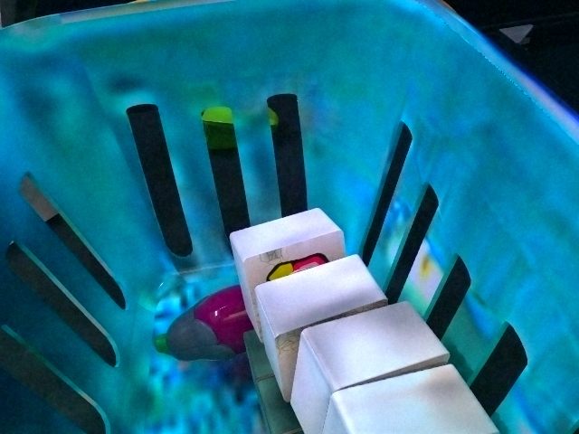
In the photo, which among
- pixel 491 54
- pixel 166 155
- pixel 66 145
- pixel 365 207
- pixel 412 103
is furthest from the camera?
pixel 166 155

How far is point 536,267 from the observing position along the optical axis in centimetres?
13.3

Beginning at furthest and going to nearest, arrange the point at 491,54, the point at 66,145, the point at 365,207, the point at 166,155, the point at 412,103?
1. the point at 166,155
2. the point at 365,207
3. the point at 66,145
4. the point at 412,103
5. the point at 491,54

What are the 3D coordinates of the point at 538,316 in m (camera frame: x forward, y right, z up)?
(0.131, 0.061, -0.025)

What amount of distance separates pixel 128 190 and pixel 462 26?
0.529ft

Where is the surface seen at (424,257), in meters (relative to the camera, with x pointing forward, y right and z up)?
(0.193, 0.049, -0.015)

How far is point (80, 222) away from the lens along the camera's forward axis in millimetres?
234

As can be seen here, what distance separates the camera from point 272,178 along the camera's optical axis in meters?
0.258

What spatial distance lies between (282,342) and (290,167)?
0.203 metres

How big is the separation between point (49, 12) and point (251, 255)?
30.8cm

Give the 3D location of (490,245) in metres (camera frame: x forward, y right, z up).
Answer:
(0.153, 0.058, -0.008)

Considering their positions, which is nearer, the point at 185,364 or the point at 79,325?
the point at 185,364

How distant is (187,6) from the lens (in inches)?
8.49

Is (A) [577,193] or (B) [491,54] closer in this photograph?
(A) [577,193]

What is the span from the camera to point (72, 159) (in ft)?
0.757

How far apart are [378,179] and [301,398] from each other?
11.0cm

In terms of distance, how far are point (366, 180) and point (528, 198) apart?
112mm

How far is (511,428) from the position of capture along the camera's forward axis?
139 millimetres

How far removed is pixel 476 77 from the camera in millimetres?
163

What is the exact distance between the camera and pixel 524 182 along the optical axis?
139mm

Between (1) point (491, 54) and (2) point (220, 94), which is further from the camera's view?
(2) point (220, 94)

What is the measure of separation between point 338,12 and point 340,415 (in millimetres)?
161

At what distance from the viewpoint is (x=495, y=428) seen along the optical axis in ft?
0.425
